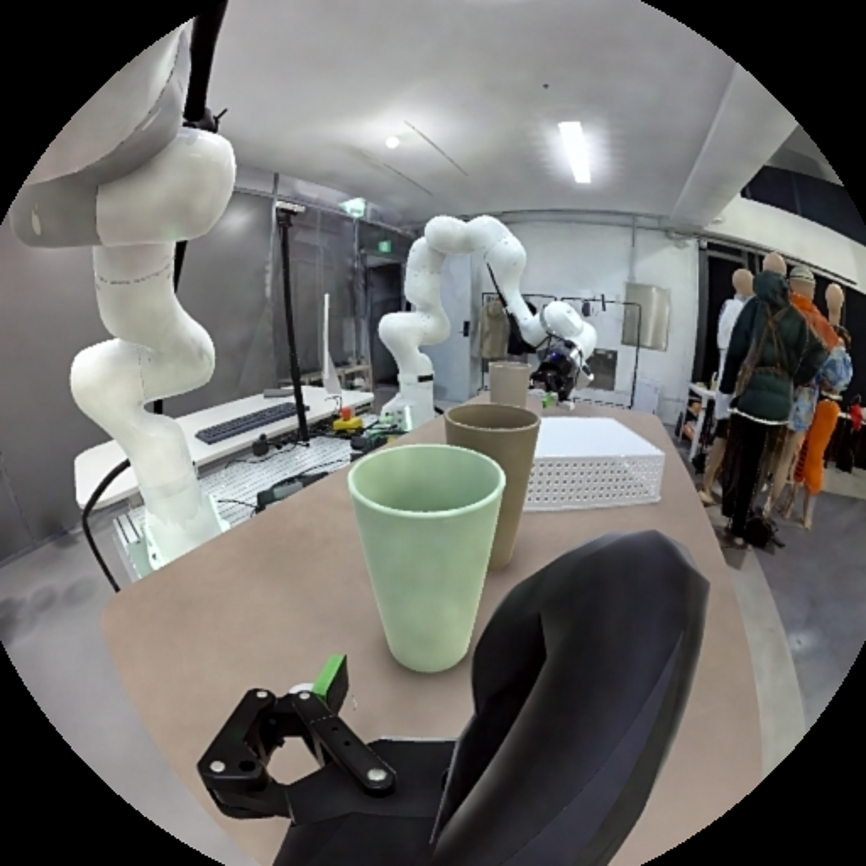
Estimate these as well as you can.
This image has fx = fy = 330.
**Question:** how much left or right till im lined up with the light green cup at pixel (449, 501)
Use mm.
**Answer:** 15 mm right.

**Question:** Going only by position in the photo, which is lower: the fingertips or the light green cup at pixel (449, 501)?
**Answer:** The fingertips.

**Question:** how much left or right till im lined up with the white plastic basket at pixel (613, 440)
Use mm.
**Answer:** 286 mm right.

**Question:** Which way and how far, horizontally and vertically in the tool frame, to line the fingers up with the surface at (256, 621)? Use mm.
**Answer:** 157 mm left / 29 mm down.

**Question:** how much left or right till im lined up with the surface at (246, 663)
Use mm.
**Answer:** 148 mm left.

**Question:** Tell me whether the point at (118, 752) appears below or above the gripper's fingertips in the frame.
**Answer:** Below.

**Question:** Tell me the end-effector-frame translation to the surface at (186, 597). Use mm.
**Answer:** 249 mm left / 26 mm down / 93 mm forward.

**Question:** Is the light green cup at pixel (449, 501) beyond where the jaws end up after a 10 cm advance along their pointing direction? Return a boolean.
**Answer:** False

